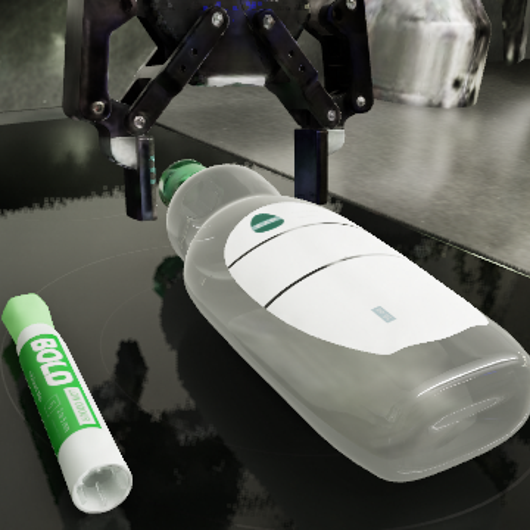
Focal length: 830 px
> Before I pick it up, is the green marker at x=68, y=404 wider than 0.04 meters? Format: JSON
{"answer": false}
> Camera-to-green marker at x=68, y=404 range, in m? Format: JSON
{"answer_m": 0.271}
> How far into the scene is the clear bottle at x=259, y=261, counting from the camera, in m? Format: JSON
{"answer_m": 0.331}
